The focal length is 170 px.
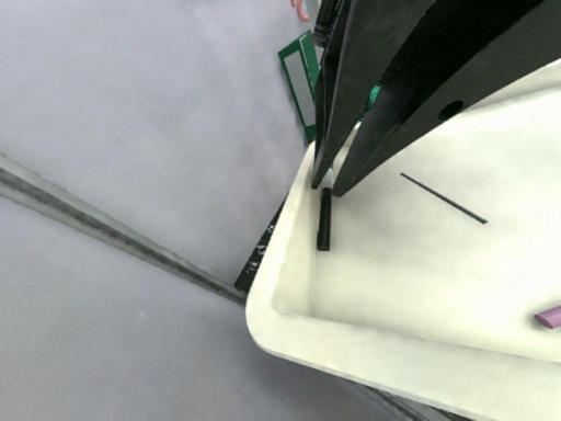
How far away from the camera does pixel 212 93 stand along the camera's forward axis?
32.8cm

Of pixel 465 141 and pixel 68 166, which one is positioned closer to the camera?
pixel 465 141

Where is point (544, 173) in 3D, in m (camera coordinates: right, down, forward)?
(0.142, -0.020, 0.090)

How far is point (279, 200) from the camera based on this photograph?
1.771 feet

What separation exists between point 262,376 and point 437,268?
0.12 meters

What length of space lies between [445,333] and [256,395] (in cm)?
8.9

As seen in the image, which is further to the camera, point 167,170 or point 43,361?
point 167,170

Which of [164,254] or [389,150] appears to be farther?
[164,254]

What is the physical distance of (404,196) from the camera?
11.7 centimetres

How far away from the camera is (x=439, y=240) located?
9.2 cm

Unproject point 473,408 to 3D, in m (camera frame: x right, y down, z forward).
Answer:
(0.036, 0.037, 0.031)

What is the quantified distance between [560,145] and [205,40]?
46.0cm

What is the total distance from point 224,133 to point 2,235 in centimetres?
32.5

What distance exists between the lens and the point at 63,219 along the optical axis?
0.18m

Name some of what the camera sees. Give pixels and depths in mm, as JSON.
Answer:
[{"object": "black pen", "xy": [324, 234], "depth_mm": 119}]

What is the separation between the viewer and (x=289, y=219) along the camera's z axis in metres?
0.10

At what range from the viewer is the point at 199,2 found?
0.29 m

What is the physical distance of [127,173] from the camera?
241 millimetres
